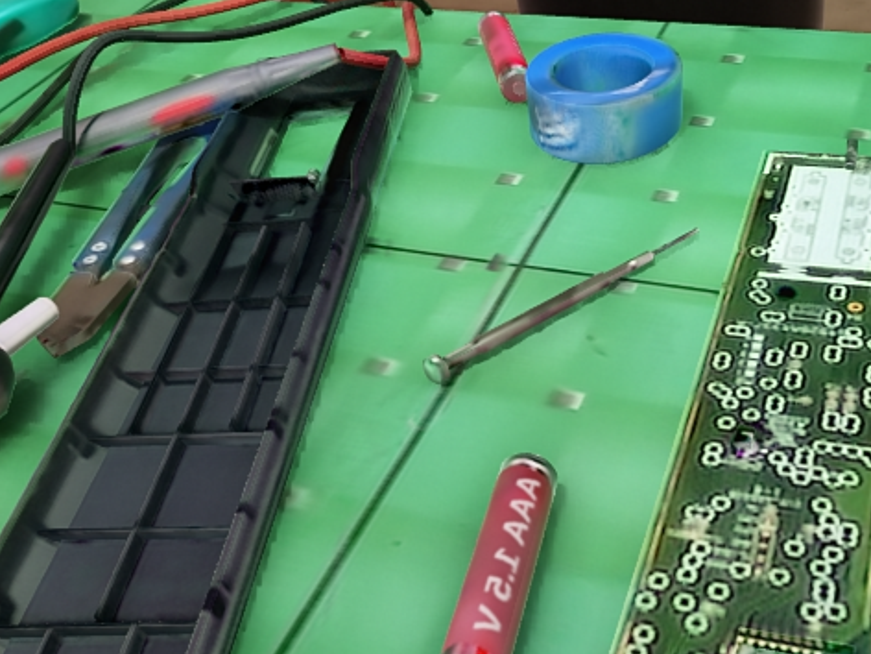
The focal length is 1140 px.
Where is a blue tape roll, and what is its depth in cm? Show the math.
Location: (619, 76)
Endpoints: (527, 97), (682, 97)
Span in the image = 682 - 527 = 155 px
Real span ≈ 3.9 cm
Depth = focal length × real span / span in the image = 1140 × 3.9 / 155 = 28.7 cm
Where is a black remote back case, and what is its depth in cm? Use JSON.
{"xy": [131, 593], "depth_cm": 18.5}
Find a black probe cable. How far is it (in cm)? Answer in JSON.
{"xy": [82, 71], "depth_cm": 28.0}
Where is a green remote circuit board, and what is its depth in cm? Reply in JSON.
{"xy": [763, 472], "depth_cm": 19.3}
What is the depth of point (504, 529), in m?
0.179
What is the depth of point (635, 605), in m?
0.174
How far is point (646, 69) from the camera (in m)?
0.297
